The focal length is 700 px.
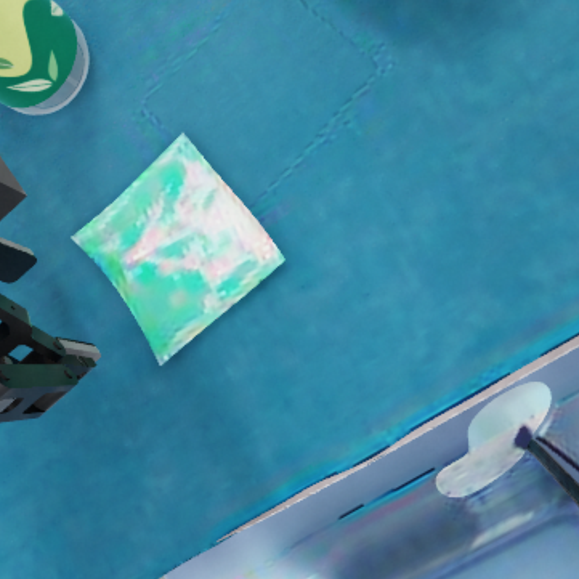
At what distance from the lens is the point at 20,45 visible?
1.249 ft

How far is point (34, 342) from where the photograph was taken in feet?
1.033

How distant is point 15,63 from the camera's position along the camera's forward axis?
15.19 inches

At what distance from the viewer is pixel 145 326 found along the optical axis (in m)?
0.394

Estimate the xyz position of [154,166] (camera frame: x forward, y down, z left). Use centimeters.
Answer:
(40.9, -7.1, 7.8)

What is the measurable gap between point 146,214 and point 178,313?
6.2cm

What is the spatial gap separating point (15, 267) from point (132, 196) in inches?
3.02

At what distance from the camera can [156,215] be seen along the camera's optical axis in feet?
1.321

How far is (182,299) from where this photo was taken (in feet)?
1.276

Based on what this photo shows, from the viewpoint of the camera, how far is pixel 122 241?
1.338 feet

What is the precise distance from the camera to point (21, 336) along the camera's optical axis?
1.017 feet

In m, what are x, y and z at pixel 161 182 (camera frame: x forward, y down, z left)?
(0.406, -0.061, 0.074)
